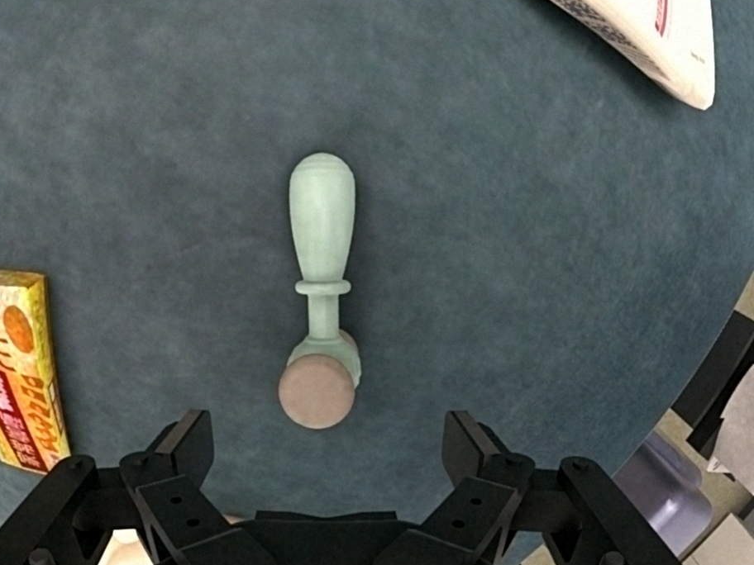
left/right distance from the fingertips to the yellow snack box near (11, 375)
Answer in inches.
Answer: left: 8.1 inches
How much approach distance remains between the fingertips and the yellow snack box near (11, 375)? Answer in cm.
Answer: approximately 6.2 centimeters
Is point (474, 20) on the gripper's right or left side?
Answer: right
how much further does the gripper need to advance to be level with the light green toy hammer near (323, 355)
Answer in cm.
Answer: approximately 2.9 centimeters
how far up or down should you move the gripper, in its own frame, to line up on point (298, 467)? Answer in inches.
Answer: down: 3.4 inches
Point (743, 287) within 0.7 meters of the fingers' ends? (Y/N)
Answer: Y
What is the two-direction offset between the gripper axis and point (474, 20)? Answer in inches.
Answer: right: 3.1 inches, up: 7.7 inches
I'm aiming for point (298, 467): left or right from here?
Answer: left
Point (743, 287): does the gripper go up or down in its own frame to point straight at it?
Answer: up
